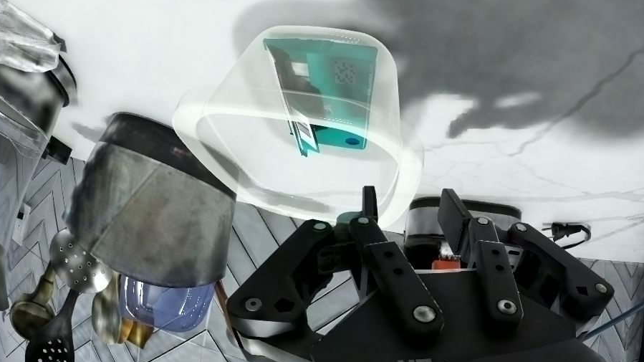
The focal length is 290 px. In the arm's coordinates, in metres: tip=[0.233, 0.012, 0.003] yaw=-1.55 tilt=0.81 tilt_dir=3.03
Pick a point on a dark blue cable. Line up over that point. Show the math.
Dark blue cable: pixel (588, 336)
Going straight down, the gripper lands at: (415, 118)
Gap right in the image ≈ 0.328 m
Gap up in the image ≈ -0.167 m
Image right, in the arm's axes = (cos(yaw), sin(yaw)) = (cos(-1.55), sin(-1.55)) = (0.021, -1.000)
Image up, in the arm's axes = (-sin(yaw), cos(yaw)) = (1.000, 0.021)
Move = gap right × image right + gap up × image up = 0.328 × (0.021, -1.000) + (-0.167) × (1.000, 0.021) = (-0.160, -0.332) m
New position = tip + move = (0.233, 0.012) + (-0.160, -0.332) = (0.073, -0.320) m
Length of the move = √((-0.160)² + (-0.332)²) = 0.369 m
Lined up already (within 0.02 m)? 0.369 ≥ 0.02, so no
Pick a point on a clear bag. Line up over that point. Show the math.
Clear bag: pixel (52, 63)
Going straight down, the gripper lands at: (415, 118)
Gap right in the image ≈ -0.296 m
Gap up in the image ≈ 0.063 m
Image right, in the arm's axes = (cos(yaw), sin(yaw)) = (cos(-1.55), sin(-1.55)) = (0.021, -1.000)
Image up, in the arm's axes = (-sin(yaw), cos(yaw)) = (1.000, 0.021)
Move = gap right × image right + gap up × image up = -0.296 × (0.021, -1.000) + 0.063 × (1.000, 0.021) = (0.057, 0.297) m
New position = tip + move = (0.233, 0.012) + (0.057, 0.297) = (0.290, 0.309) m
Length of the move = √(0.057² + 0.297²) = 0.302 m
Lined up already (within 0.02 m)? 0.302 ≥ 0.02, so no
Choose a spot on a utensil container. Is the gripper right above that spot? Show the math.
Utensil container: pixel (114, 215)
Going straight down, the gripper lands at: (415, 118)
Gap right in the image ≈ -0.253 m
Gap up in the image ≈ -0.054 m
Image right, in the arm's axes = (cos(yaw), sin(yaw)) = (cos(-1.55), sin(-1.55)) = (0.021, -1.000)
Image up, in the arm's axes = (-sin(yaw), cos(yaw)) = (1.000, 0.021)
Move = gap right × image right + gap up × image up = -0.253 × (0.021, -1.000) + (-0.054) × (1.000, 0.021) = (-0.059, 0.252) m
New position = tip + move = (0.233, 0.012) + (-0.059, 0.252) = (0.174, 0.264) m
Length of the move = √((-0.059)² + 0.252²) = 0.259 m
Lined up (within 0.02 m)? 0.259 ≥ 0.02, so no
